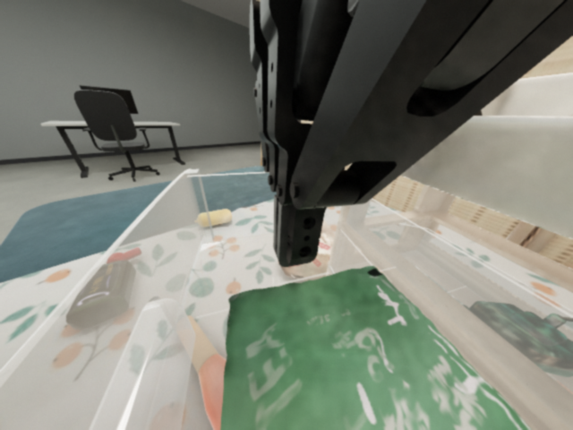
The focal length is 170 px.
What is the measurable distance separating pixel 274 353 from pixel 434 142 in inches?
3.37

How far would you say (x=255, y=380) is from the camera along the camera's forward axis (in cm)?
6.1

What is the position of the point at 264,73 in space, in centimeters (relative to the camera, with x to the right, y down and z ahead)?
(-0.8, -5.3, 6.4)

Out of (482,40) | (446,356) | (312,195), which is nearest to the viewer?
(482,40)

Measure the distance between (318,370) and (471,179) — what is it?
0.302ft

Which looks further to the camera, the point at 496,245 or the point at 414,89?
the point at 496,245

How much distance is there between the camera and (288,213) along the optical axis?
0.258 feet

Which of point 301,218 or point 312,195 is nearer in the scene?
point 312,195

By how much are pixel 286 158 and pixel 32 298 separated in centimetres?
37.9

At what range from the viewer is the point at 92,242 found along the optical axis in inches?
12.24

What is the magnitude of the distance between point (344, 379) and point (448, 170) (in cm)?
9.1

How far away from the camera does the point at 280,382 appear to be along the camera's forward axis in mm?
60

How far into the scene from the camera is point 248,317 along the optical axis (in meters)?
0.081

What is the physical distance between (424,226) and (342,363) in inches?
8.23

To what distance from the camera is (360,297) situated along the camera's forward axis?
8.9 cm

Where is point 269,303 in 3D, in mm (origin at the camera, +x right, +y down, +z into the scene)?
(-9, 46, 88)

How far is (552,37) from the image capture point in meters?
0.021

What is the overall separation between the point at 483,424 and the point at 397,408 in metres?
0.025

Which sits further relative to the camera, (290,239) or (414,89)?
(290,239)

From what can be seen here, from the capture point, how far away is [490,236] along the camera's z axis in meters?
0.153

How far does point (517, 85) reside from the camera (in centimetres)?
13.6

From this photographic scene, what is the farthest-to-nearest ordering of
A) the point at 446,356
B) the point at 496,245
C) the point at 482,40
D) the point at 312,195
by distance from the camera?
1. the point at 496,245
2. the point at 446,356
3. the point at 312,195
4. the point at 482,40

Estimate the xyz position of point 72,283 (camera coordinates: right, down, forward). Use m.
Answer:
(-0.297, 0.095, 0.236)
